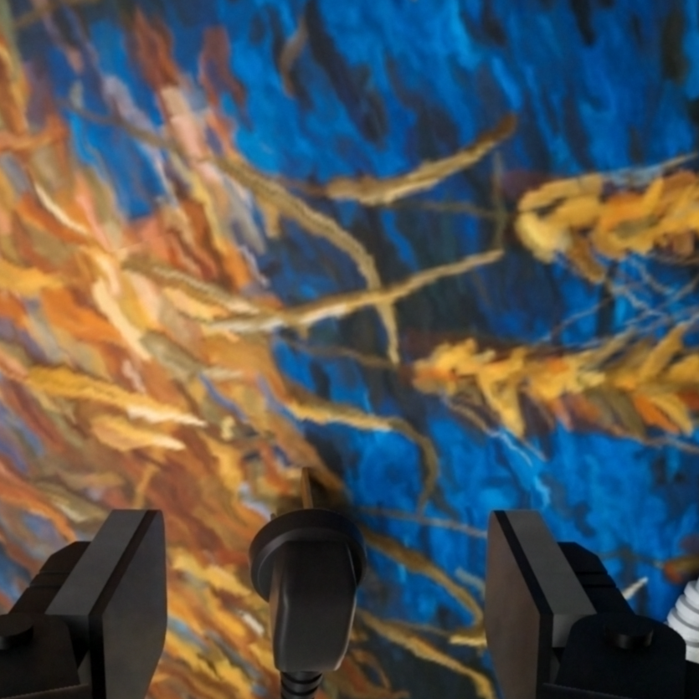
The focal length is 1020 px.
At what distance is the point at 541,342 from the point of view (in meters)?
0.282

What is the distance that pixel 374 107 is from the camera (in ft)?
0.846

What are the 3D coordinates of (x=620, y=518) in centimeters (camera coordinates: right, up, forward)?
(8.1, -5.1, 30.3)

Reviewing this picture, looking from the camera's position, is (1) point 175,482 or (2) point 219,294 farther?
(1) point 175,482

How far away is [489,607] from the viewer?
15.0cm

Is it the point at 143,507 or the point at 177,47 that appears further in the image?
the point at 143,507

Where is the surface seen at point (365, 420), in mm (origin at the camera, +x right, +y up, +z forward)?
(5, -20, 290)

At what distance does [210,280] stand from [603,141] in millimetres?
109

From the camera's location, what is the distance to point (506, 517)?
0.144 meters

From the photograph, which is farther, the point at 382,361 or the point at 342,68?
the point at 382,361

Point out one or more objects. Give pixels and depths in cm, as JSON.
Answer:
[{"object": "black power cord plug", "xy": [306, 582], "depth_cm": 26.0}]

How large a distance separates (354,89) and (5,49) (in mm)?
86

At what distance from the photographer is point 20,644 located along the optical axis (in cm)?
10.5

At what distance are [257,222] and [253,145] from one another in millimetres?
20

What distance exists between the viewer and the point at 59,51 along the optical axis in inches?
9.92

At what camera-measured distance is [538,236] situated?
27.0cm

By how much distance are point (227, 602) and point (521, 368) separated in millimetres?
116

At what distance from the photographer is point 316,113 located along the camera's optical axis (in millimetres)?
258
